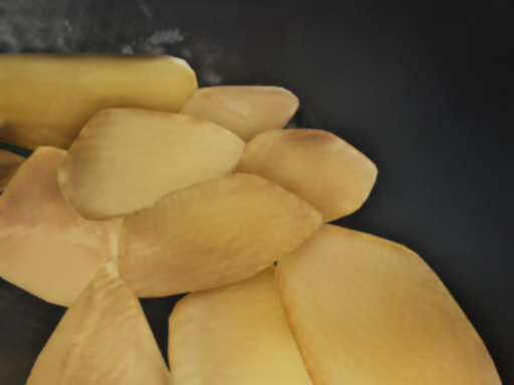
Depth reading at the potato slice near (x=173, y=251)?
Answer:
From where the picture was taken, the potato slice near (x=173, y=251) is about 7.3 centimeters away.
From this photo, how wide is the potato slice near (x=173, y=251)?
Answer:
To grasp the potato slice near (x=173, y=251), the gripper must open about 3.2 centimeters.
